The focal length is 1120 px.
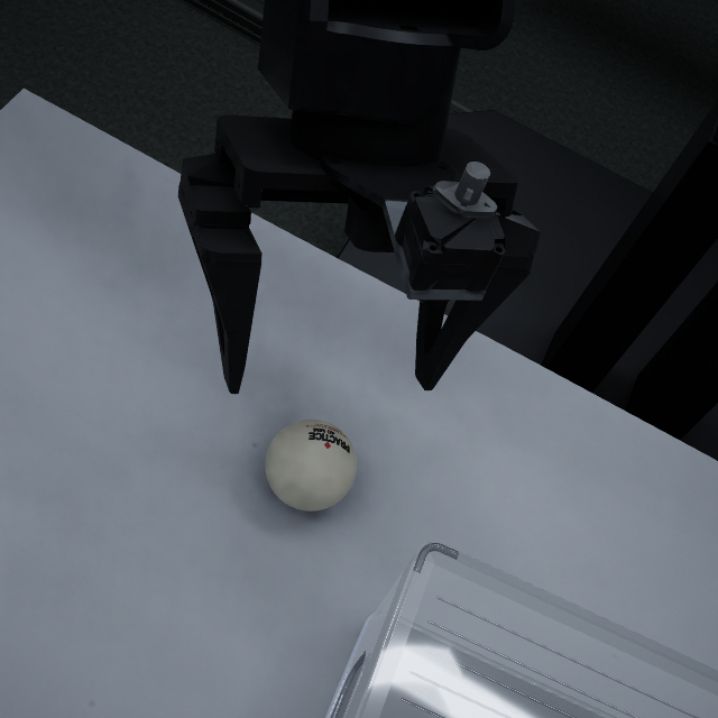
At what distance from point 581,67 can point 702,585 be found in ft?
4.578

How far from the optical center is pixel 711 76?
1861mm

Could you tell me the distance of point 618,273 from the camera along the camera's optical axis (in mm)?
940

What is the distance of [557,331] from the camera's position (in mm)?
1130

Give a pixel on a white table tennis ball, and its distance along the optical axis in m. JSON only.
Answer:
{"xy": [328, 463], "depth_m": 0.472}

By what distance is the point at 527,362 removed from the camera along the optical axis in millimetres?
578

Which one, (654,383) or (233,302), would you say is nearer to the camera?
(233,302)

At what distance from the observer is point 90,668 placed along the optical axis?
0.440 meters

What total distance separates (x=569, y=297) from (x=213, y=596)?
77.6cm

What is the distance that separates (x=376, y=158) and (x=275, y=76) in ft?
0.149

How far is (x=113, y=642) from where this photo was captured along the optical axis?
0.448 meters

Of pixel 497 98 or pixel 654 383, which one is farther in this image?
pixel 497 98

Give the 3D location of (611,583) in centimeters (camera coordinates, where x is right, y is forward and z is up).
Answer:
(11.7, 51.9, -10.4)

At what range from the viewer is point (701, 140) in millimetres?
846

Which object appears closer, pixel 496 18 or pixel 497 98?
pixel 496 18

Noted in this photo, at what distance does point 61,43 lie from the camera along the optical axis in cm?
153.6

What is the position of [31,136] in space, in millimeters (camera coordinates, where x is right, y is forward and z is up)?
(-169, 577, 115)

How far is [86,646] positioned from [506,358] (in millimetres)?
254
